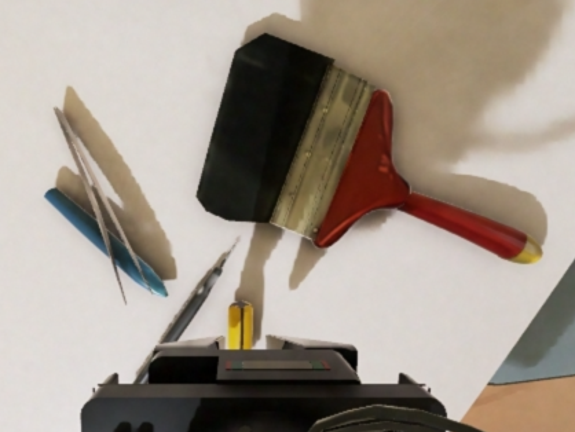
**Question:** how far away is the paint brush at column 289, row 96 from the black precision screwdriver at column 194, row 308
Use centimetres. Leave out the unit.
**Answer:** 14.6

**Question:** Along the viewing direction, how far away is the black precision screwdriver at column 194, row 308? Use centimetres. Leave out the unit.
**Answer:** 16.6

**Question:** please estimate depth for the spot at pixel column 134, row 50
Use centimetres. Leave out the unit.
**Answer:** 15.9

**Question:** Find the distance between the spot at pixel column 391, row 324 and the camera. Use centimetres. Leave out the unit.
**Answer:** 21.1

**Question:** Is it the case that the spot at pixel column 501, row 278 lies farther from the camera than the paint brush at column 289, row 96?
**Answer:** yes

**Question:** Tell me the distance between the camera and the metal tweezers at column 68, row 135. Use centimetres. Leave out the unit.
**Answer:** 14.6

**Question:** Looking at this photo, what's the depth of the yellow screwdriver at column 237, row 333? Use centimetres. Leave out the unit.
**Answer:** 16.7

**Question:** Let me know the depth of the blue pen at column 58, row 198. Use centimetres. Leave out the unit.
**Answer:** 14.2

